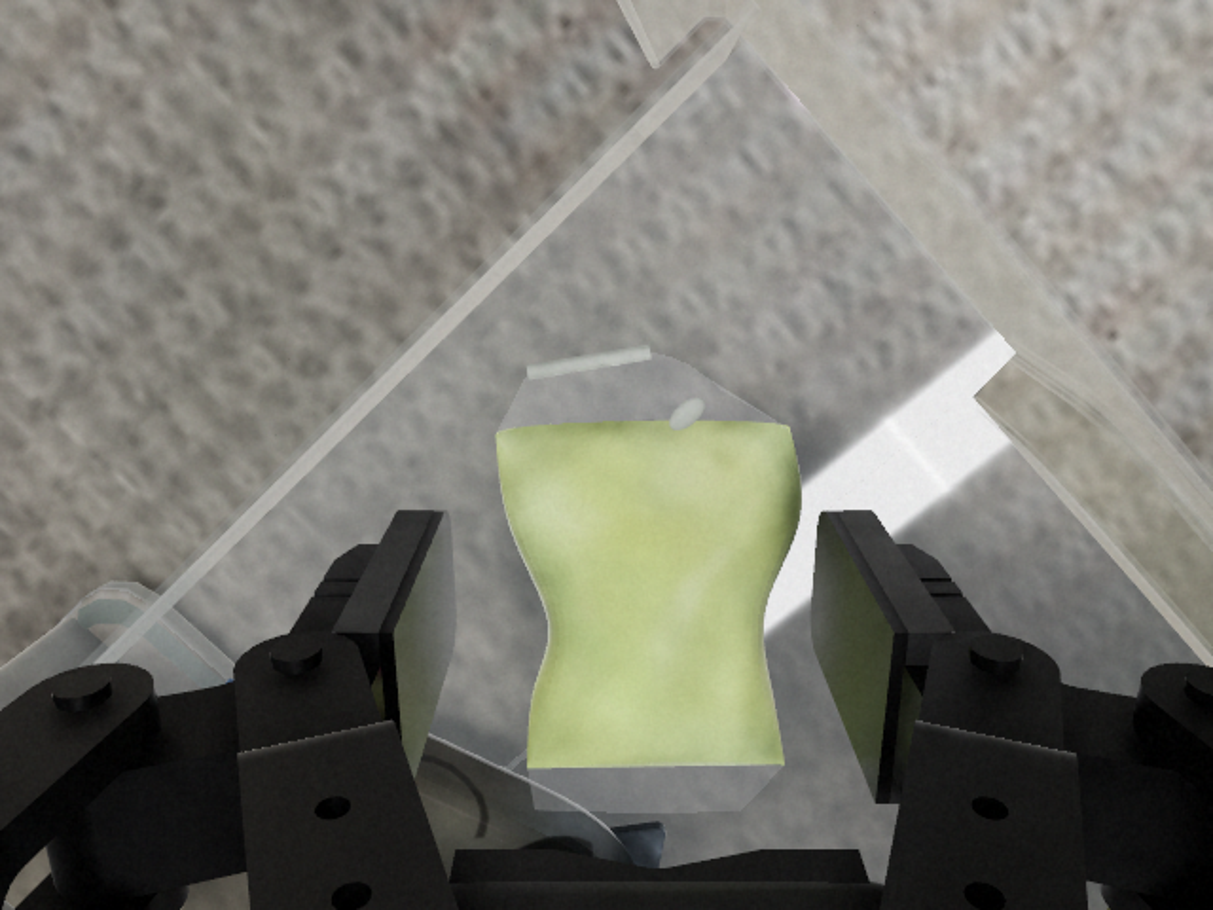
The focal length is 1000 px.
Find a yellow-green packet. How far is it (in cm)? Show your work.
Position in the image: (675, 543)
Opposite edges: (637, 347), (682, 812)
Size in the image = sqrt((682 - 637)^2 + (812 - 347)^2) = 467 px
Real size ≈ 6.8 cm
Distance from the camera = focal length * real size / size in the image = 1000 * 6.8 / 467 = 14.6 cm
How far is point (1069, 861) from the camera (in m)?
0.066
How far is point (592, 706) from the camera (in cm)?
14.3
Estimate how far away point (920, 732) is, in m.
0.079
